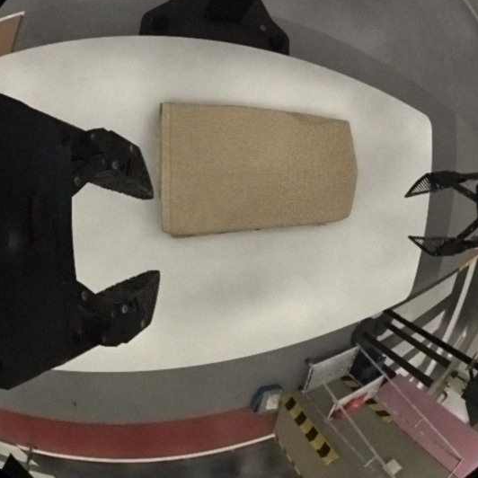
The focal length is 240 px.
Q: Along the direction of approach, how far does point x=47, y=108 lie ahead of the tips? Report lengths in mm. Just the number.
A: 27
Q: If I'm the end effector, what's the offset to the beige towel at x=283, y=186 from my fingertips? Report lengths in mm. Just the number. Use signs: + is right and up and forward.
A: 126, 69, 171
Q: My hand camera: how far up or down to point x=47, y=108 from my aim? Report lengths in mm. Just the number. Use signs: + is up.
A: 182
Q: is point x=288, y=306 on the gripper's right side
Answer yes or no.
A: Yes
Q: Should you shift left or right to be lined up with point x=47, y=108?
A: left
